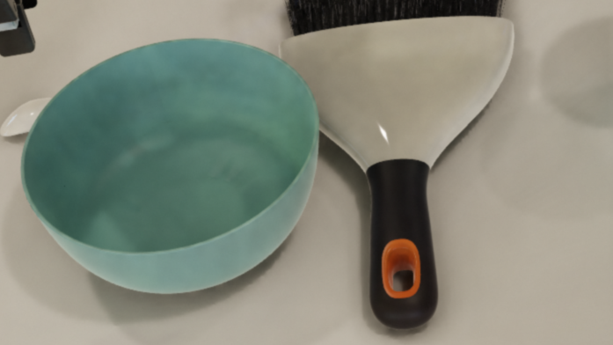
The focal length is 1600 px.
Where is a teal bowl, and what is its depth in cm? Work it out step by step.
Location: (121, 192)
Endpoints: (21, 165), (316, 165)
Size in the image = 316 - 21 = 295 px
Real size: about 17.4 cm
Depth = focal length * real size / size in the image = 1600 * 17.4 / 295 = 94.4 cm
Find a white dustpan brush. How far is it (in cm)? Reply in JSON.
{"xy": [391, 93], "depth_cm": 94.7}
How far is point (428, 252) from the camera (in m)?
0.874
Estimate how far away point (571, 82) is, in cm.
98.1
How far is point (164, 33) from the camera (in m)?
1.075
